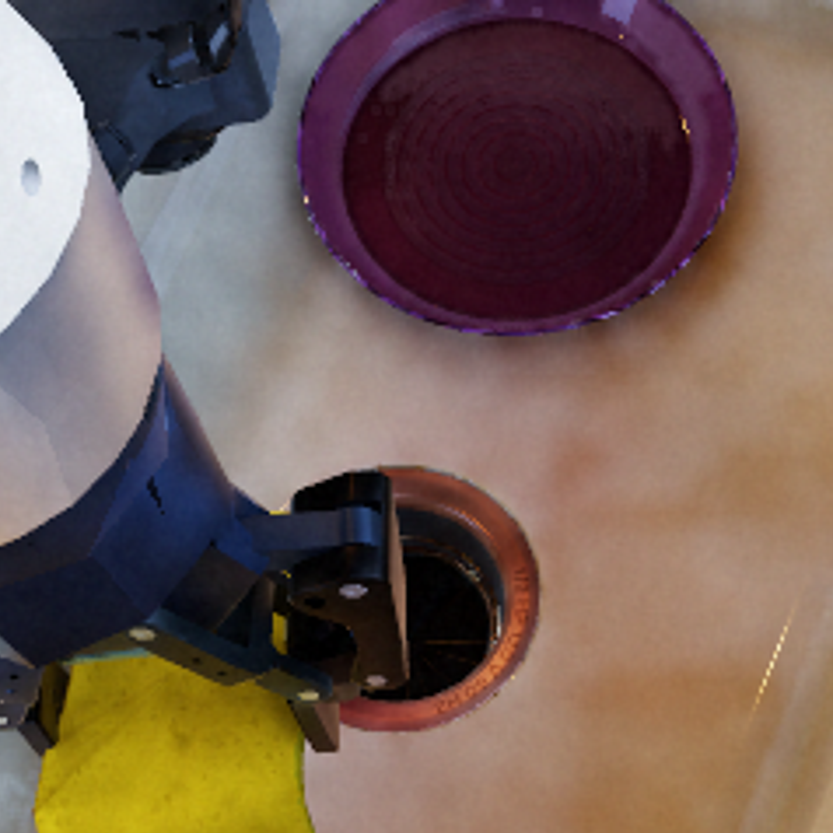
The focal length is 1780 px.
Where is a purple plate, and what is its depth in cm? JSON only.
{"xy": [404, 187], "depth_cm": 77.3}
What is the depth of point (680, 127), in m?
0.773
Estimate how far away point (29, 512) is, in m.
0.310
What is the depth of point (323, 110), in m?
0.777
